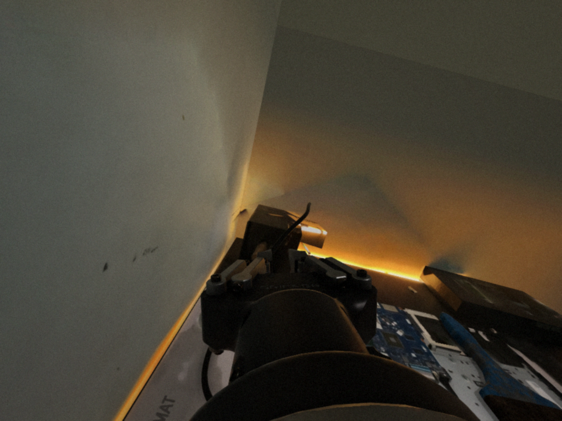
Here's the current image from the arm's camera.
Operator: Can you tell how far the point at (551, 387) is from the camera?
[A] 32.0 cm
[B] 14.8 cm
Robot: A
Operator: How far off is the blue handled brush @ (509, 407) from the flat dark box @ (546, 326)?
[A] 11.5 cm
[B] 18.6 cm
[C] 49.3 cm
[D] 30.3 cm
Robot: D
Operator: Estimate how far the point at (503, 365) lies from the point at (224, 280) in the physical scene.
[A] 47.6 cm
[B] 23.2 cm
Robot: A
Operator: Work out how far the black looped cable @ (204, 376) is from the camera's viewpoint.
[A] 33.4 cm
[B] 21.9 cm
Robot: B
Operator: Distance of the blue handled brush @ (509, 407) from camera < 12 cm?
[A] Yes
[B] No
Robot: B
Operator: Can you tell if the point at (505, 293) is more than 30 cm away from the camera?
[A] No
[B] Yes
Robot: B
Operator: Tell me which of the flat dark box @ (546, 326) and the point at (503, 365) is more distant from the lens.
[A] the flat dark box @ (546, 326)
[B] the point at (503, 365)
Robot: A
Operator: At what distance from the camera does the point at (265, 226) appear?
[A] 24.2 cm
[B] 38.3 cm
Robot: B
